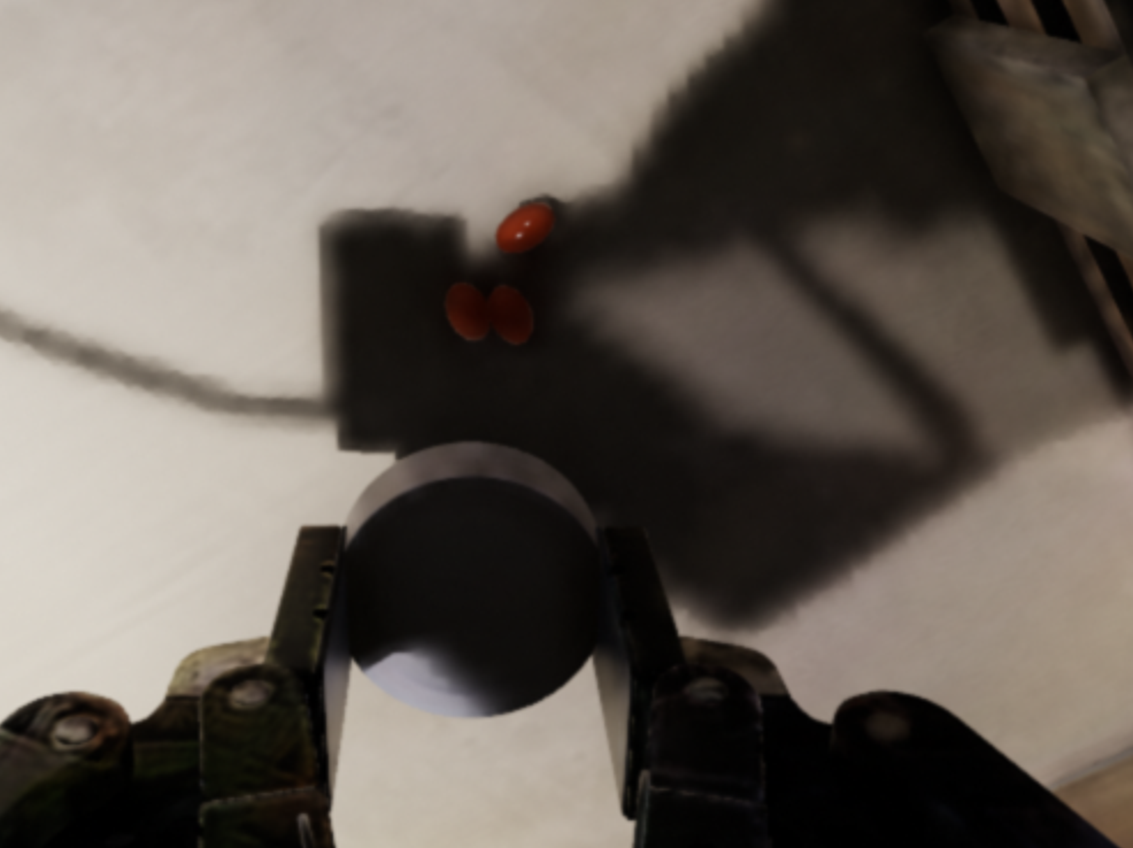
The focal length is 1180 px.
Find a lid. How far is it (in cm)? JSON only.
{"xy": [520, 575], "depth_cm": 16.7}
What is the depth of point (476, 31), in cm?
18.5
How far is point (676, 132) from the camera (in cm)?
19.0
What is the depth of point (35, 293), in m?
0.199
